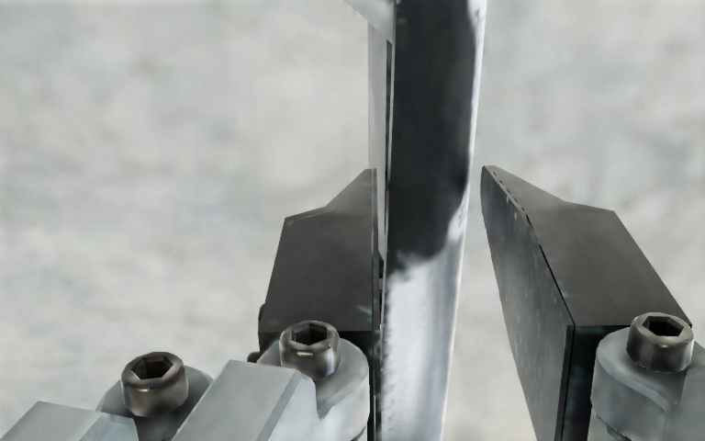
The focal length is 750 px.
the depth at the spot at pixel (458, 19)? Measure in inches.
4.3
At what distance from the camera does the spot at pixel (318, 435) appear? Measure in inches.
2.3
Measure the straight-line distance from the spot at pixel (507, 197) to the spot at pixel (318, 435). Measure in inches.
2.2
For this image, is the camera closer to the spot at pixel (565, 420) or not, when compared with the spot at pixel (388, 57)? (yes/no)
yes
How far from the camera would you say the spot at pixel (376, 48) is? Measure in inches.
5.0
Distance from camera to the spot at pixel (507, 197): does it exceed 2 in? (yes/no)
yes
quick q: the spot at pixel (403, 293) under 3 in from the cam? (yes/no)
no
